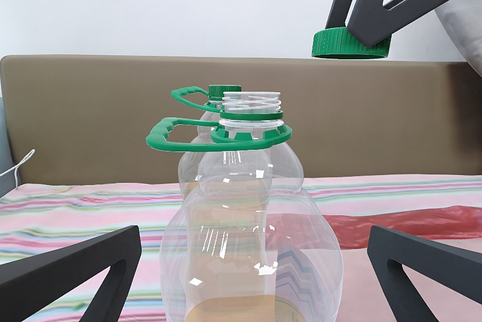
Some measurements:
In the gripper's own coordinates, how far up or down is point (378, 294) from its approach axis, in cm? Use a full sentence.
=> The up/down offset of point (378, 294) from the tool axis, in the gripper frame, is 23.5 cm down.
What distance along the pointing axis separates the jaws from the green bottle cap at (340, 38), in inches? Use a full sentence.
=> The fingertips would draw level with the green bottle cap at (340, 38) after a forward move of 1.7 in.
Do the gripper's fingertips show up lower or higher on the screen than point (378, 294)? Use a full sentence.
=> The gripper's fingertips are higher in the image.
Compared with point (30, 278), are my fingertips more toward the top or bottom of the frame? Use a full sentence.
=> The fingertips are closer to the top edge than point (30, 278).
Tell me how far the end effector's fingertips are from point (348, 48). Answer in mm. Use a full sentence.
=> Point (348, 48) sits 101 mm from the gripper's fingertips.
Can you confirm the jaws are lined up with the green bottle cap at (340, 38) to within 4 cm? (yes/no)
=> No
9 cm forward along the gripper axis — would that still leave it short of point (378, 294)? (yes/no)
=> Yes
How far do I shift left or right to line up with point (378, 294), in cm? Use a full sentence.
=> Laterally, point (378, 294) lies away from the gripper tips by 19.4 cm to the right.
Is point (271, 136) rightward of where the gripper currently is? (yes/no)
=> Yes
